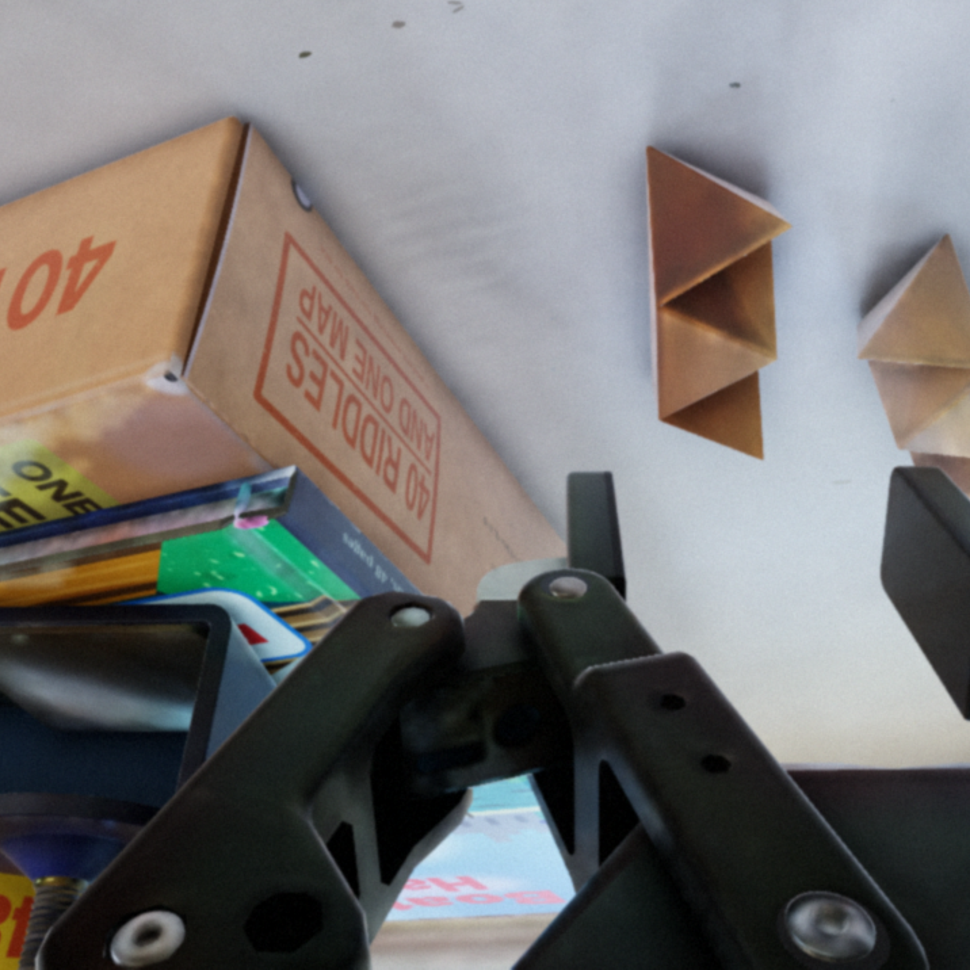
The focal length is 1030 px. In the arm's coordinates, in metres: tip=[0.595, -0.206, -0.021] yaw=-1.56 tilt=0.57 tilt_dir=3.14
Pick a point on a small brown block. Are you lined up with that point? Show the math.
Small brown block: at (692, 346)
Spot straight below the gripper: (726, 380)
Offset right in the picture ≈ -0.007 m
Offset up in the picture ≈ 0.009 m
Picture right, in the arm's axes = (cos(yaw), sin(yaw)) = (cos(-1.56), sin(-1.56)) = (0.011, -1.000)
Picture up, in the arm's axes = (-sin(yaw), cos(yaw)) = (1.000, 0.011)
Move = offset right * picture right + offset up * picture up = -0.007 * (0.011, -1.000) + 0.009 * (1.000, 0.011) = (0.009, 0.007) m
Target = tip + move = (0.595, -0.206) + (0.009, 0.007) = (0.604, -0.199) m
Distance to move = sqrt(0.009^2 + 0.007^2) = 0.011 m
Lined up (within 0.02 m)? 0.011 < 0.02, so yes
